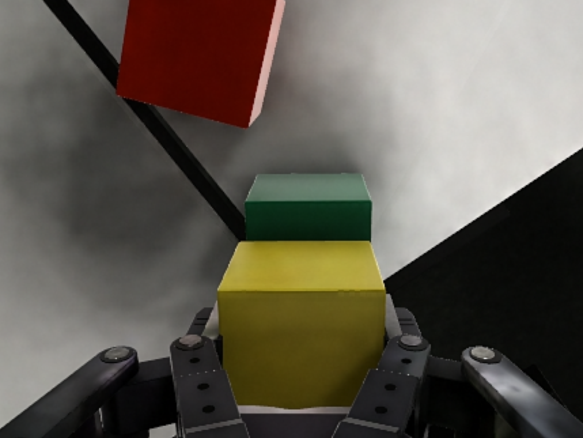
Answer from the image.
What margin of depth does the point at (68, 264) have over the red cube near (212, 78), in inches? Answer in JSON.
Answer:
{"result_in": 3.1}
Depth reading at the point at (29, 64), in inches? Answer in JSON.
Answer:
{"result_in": 10.0}
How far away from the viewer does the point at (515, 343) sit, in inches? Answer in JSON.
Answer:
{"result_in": 43.2}
